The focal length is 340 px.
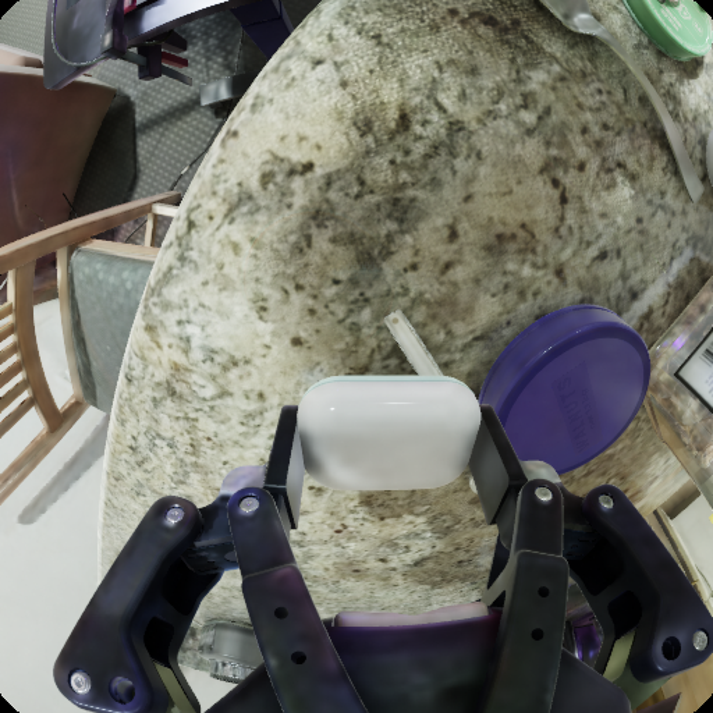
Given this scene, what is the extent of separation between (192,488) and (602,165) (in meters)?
0.332

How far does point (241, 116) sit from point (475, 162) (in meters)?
0.099

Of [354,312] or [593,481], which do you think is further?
[593,481]

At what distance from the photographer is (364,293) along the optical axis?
0.150m

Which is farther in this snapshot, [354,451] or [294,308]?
[294,308]

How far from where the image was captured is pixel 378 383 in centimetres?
10.0

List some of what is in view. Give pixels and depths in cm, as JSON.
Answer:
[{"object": "white plastic spoon", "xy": [394, 325], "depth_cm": 15.6}, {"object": "metal spoon", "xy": [695, 184], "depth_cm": 10.6}, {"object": "wooden chair", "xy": [98, 334], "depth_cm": 51.6}, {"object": "small white case", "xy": [393, 454], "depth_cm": 10.2}]

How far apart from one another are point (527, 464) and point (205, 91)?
1.141 metres

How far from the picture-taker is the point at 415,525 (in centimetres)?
25.0

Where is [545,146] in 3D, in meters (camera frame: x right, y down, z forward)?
(0.083, -0.092, 0.113)

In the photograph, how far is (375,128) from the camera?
114mm

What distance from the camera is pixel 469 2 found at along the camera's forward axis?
0.079 metres

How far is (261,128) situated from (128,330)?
21.61 inches

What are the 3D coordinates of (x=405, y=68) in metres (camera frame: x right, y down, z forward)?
(0.020, -0.114, 0.099)

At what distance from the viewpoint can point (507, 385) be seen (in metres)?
0.153

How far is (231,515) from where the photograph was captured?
2.65 inches

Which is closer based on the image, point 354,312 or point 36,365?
point 354,312

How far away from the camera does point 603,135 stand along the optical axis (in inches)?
4.16
